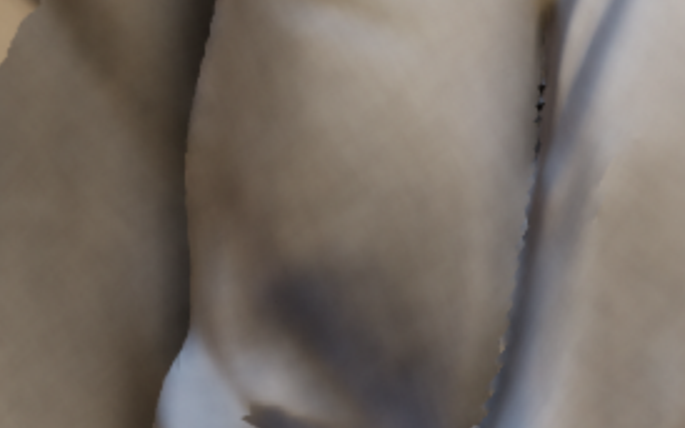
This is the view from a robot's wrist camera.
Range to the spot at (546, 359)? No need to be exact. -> Approximately 4 in.
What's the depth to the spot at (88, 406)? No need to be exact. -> Approximately 6 in.
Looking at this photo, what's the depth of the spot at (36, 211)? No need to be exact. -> Approximately 6 in.
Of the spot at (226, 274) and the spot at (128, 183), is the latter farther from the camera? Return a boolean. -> True
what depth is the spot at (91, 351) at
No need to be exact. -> Approximately 6 in.
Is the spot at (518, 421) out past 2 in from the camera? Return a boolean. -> True
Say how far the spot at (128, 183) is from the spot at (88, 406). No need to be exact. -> Approximately 1 in.
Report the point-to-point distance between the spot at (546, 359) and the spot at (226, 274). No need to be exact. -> Approximately 1 in.
